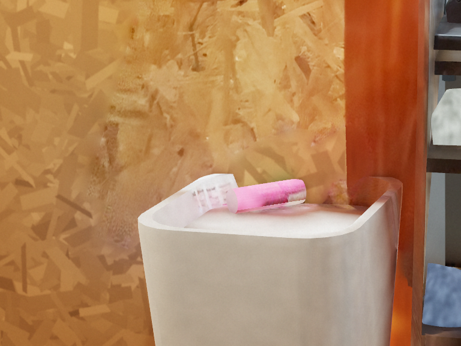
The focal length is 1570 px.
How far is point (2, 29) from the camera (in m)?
2.044
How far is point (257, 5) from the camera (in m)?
1.962
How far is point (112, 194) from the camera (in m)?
2.062
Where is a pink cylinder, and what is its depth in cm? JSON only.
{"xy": [266, 195], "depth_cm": 197.1}
